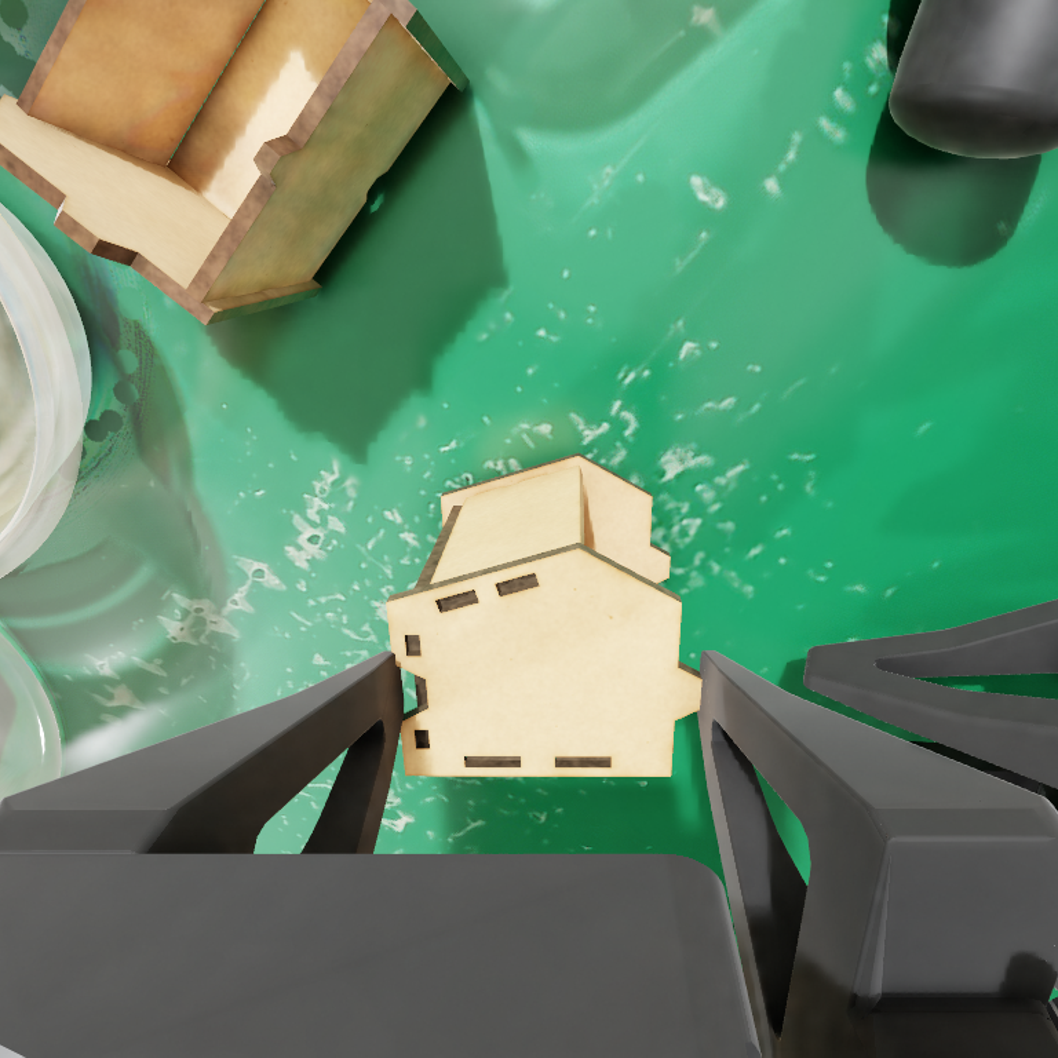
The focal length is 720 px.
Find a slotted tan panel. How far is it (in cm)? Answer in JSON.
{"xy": [616, 695], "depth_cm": 14.3}
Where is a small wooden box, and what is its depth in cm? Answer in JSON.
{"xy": [349, 113], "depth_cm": 11.7}
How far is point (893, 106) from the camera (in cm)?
14.3
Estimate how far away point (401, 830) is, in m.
0.237
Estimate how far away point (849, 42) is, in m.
0.153
